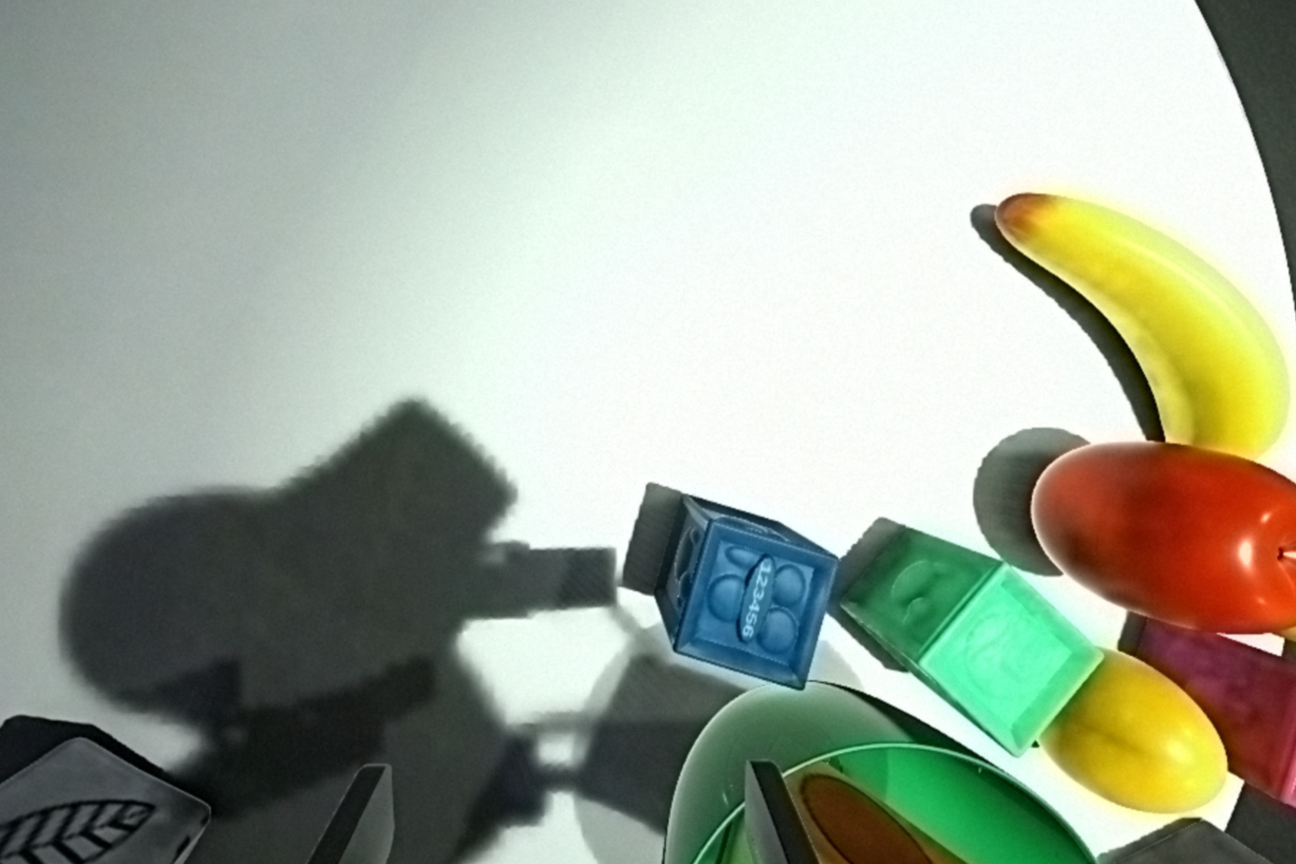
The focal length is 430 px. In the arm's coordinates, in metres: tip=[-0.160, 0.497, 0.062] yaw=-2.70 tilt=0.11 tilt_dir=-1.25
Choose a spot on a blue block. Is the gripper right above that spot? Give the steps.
Blue block: at (734, 583)
Where the gripper would land: (578, 589)
Gap right in the picture ≈ 0.063 m
Gap up in the picture ≈ 0.023 m
Picture right, in the arm's axes = (cos(yaw), sin(yaw)) = (cos(-2.70), sin(-2.70)) = (-0.904, -0.427)
Picture up, in the arm's axes = (-sin(yaw), cos(yaw)) = (0.427, -0.904)
Move = gap right * picture right + gap up * picture up = 0.063 * (-0.904, -0.427) + 0.023 * (0.427, -0.904) = (-0.047, -0.048) m
New position = tip + move = (-0.160, 0.497) + (-0.047, -0.048) = (-0.207, 0.449) m
Distance to move = sqrt((-0.047)^2 + (-0.048)^2) = 0.067 m
Lined up (within 0.02 m)? 0.067 >= 0.02, so no
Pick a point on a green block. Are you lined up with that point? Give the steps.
Green block: at (1011, 645)
Where the gripper would land: (578, 589)
Gap right in the picture ≈ 0.173 m
Gap up in the picture ≈ -0.001 m
Picture right, in the arm's axes = (cos(yaw), sin(yaw)) = (cos(-2.70), sin(-2.70)) = (-0.904, -0.427)
Picture up, in the arm's axes = (-sin(yaw), cos(yaw)) = (0.427, -0.904)
Move = gap right * picture right + gap up * picture up = 0.173 * (-0.904, -0.427) + (-0.001) * (0.427, -0.904) = (-0.157, -0.073) m
New position = tip + move = (-0.160, 0.497) + (-0.157, -0.073) = (-0.317, 0.424) m
Distance to move = sqrt((-0.157)^2 + (-0.073)^2) = 0.173 m
Lined up (within 0.02 m)? 0.173 >= 0.02, so no
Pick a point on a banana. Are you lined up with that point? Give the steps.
Banana: at (1163, 286)
Where the gripper would land: (578, 589)
Gap right in the picture ≈ 0.266 m
Gap up in the picture ≈ 0.147 m
Picture right, in the arm's axes = (cos(yaw), sin(yaw)) = (cos(-2.70), sin(-2.70)) = (-0.904, -0.427)
Picture up, in the arm's axes = (-sin(yaw), cos(yaw)) = (0.427, -0.904)
Move = gap right * picture right + gap up * picture up = 0.266 * (-0.904, -0.427) + 0.147 * (0.427, -0.904) = (-0.178, -0.246) m
New position = tip + move = (-0.160, 0.497) + (-0.178, -0.246) = (-0.338, 0.251) m
Distance to move = sqrt((-0.178)^2 + (-0.246)^2) = 0.304 m
Lined up (within 0.02 m)? 0.304 >= 0.02, so no
